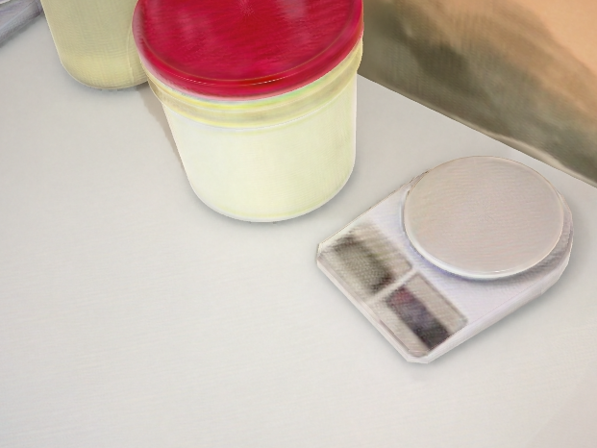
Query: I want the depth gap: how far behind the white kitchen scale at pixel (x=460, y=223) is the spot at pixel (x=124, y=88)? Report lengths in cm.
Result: 21.7 centimetres
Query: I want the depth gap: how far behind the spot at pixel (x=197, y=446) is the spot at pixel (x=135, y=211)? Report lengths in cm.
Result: 17.8 centimetres
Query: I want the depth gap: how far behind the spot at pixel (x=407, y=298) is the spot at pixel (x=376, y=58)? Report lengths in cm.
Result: 18.3 centimetres
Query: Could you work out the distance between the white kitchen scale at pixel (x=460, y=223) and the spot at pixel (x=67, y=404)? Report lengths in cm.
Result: 37.7 centimetres
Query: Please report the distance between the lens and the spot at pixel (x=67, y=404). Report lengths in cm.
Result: 97.8 centimetres
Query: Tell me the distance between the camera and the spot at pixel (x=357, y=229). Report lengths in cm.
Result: 105.1 centimetres
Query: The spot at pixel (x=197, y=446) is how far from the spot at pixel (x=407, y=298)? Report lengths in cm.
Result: 22.0 centimetres
